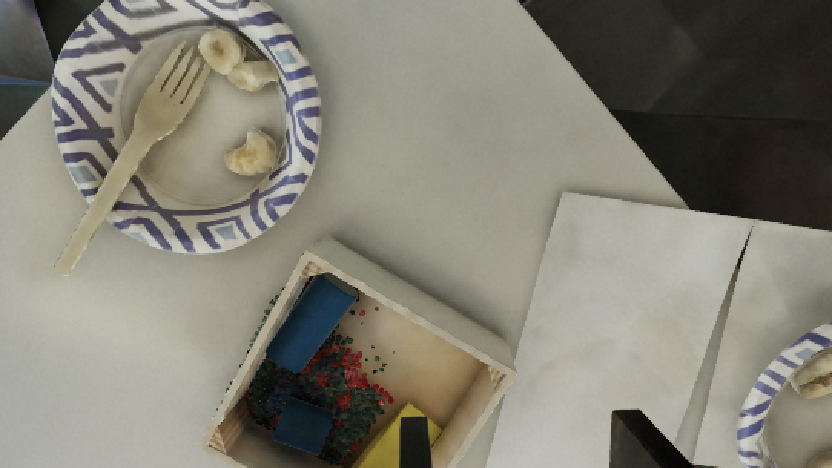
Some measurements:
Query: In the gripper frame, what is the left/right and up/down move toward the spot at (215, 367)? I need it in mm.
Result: 150 mm left, then 63 mm down
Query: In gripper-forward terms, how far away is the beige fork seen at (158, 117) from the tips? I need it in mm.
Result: 235 mm
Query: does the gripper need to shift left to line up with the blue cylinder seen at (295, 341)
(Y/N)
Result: Y
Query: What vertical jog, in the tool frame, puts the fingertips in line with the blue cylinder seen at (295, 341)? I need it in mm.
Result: 34 mm down
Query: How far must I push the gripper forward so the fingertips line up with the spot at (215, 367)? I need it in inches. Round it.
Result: 10 in
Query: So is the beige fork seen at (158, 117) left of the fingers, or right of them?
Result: Left
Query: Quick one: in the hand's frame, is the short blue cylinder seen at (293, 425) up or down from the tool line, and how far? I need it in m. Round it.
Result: 0.09 m down
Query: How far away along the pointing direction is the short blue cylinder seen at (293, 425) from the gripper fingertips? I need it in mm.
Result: 211 mm
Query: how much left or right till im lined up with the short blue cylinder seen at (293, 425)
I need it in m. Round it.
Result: 0.09 m left
